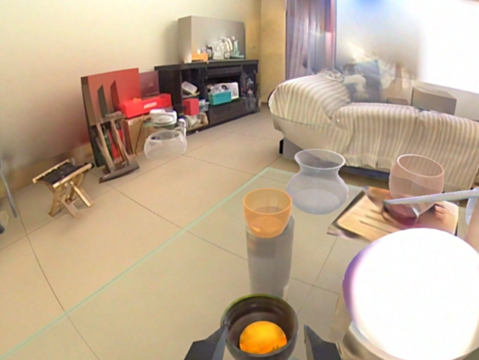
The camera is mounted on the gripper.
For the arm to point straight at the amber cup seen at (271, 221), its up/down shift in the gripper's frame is 44 millimetres up.
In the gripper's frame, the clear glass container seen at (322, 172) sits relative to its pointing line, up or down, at 111 millimetres up.
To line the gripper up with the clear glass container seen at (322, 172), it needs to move 79 millimetres to the right.
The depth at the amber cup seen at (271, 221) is 317 millimetres.
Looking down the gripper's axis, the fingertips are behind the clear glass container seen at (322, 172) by 221 millimetres.
